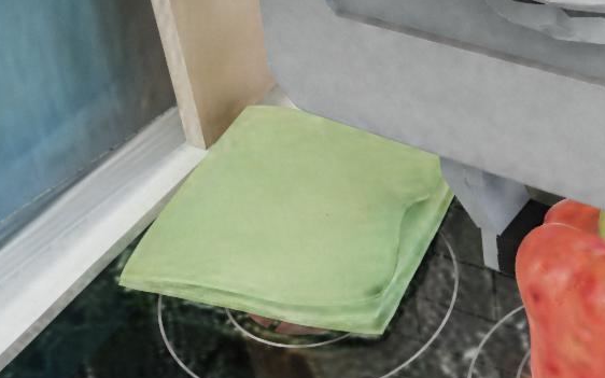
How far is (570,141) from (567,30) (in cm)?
4.2

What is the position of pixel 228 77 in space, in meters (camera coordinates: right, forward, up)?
(-0.032, 0.463, 0.049)

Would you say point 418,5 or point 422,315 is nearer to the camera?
point 418,5

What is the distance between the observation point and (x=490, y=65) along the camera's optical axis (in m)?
0.250

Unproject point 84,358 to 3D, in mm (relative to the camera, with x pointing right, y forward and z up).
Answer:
(-75, 370, -58)

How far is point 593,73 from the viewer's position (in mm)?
236

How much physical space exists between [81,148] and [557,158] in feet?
1.009

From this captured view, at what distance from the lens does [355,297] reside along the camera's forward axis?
357 millimetres

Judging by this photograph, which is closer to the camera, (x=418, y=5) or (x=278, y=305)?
(x=418, y=5)

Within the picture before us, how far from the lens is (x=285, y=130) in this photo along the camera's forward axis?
43.8 cm

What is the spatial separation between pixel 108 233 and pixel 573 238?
8.14 inches

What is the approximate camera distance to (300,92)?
30.3 centimetres

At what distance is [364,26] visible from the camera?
0.270m

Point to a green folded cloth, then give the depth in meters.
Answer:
(300, 231), 0.380 meters

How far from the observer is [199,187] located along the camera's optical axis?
415 mm

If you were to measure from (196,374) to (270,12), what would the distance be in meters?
0.132

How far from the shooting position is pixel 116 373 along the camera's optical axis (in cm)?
36.2
